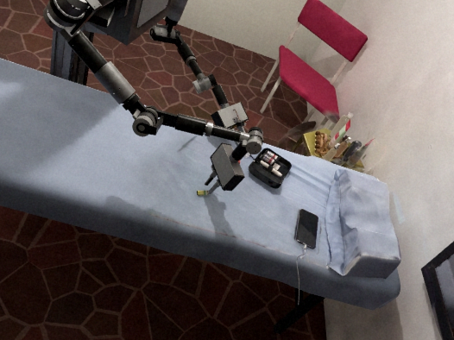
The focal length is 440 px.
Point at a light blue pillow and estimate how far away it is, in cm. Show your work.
Position in the image: (350, 246)
Edge pixels: (325, 225), (391, 223)
Size in the image = sqrt((391 - 325)^2 + (225 - 223)^2) = 66 px
True size ≈ 25.7 cm
Distance = focal length * true size / size in the image = 440 * 25.7 / 66 = 171.3 cm
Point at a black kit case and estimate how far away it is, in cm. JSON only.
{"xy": [264, 176], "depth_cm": 178.4}
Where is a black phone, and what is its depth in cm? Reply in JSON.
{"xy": [305, 227], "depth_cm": 173.2}
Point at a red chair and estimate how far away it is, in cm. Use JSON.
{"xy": [318, 19], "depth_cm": 295.6}
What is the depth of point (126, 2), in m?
1.379
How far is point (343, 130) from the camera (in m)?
2.301
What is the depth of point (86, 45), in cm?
129.2
